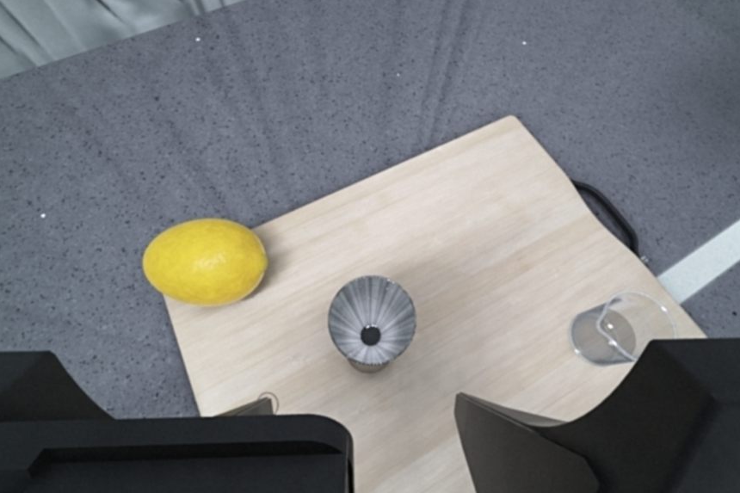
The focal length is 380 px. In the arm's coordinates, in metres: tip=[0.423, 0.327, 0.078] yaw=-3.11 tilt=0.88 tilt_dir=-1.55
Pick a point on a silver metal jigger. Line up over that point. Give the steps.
Silver metal jigger: pixel (378, 333)
Where the gripper would land: (364, 403)
Offset right in the image ≈ 0.008 m
Offset up in the image ≈ 0.041 m
Image right, in the arm's axes = (cos(yaw), sin(yaw)) = (cos(-3.11), sin(-3.11)) = (-1.000, -0.032)
Image up, in the arm's axes = (-sin(yaw), cos(yaw)) = (0.032, -1.000)
Move = offset right × image right + offset up × image up = 0.008 × (-1.000, -0.032) + 0.041 × (0.032, -1.000) = (-0.007, -0.041) m
Goal = tip + move = (0.423, 0.327) + (-0.007, -0.041) = (0.416, 0.286) m
Length of the move = √((-0.007)² + (-0.041)²) = 0.042 m
Lined up to begin with (within 0.02 m)? 0.042 ≥ 0.02, so no
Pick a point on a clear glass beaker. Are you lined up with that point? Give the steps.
Clear glass beaker: pixel (625, 323)
Where the gripper would land: (364, 403)
Offset right in the image ≈ 0.200 m
Offset up in the image ≈ 0.050 m
Image right, in the arm's axes = (cos(yaw), sin(yaw)) = (cos(-3.11), sin(-3.11)) = (-1.000, -0.032)
Image up, in the arm's axes = (-sin(yaw), cos(yaw)) = (0.032, -1.000)
Move = offset right × image right + offset up × image up = 0.200 × (-1.000, -0.032) + 0.050 × (0.032, -1.000) = (-0.198, -0.056) m
Goal = tip + move = (0.423, 0.327) + (-0.198, -0.056) = (0.225, 0.271) m
Length of the move = √((-0.198)² + (-0.056)²) = 0.206 m
Lined up (within 0.02 m)? 0.206 ≥ 0.02, so no
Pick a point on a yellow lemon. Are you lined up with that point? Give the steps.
Yellow lemon: pixel (227, 258)
Where the gripper would land: (364, 403)
Offset right in the image ≈ -0.093 m
Offset up in the image ≈ 0.091 m
Image right, in the arm's axes = (cos(yaw), sin(yaw)) = (cos(-3.11), sin(-3.11)) = (-1.000, -0.032)
Image up, in the arm's axes = (-sin(yaw), cos(yaw)) = (0.032, -1.000)
Move = offset right × image right + offset up × image up = -0.093 × (-1.000, -0.032) + 0.091 × (0.032, -1.000) = (0.096, -0.088) m
Goal = tip + move = (0.423, 0.327) + (0.096, -0.088) = (0.519, 0.239) m
Length of the move = √(0.096² + (-0.088)²) = 0.130 m
Lined up (within 0.02 m)? 0.130 ≥ 0.02, so no
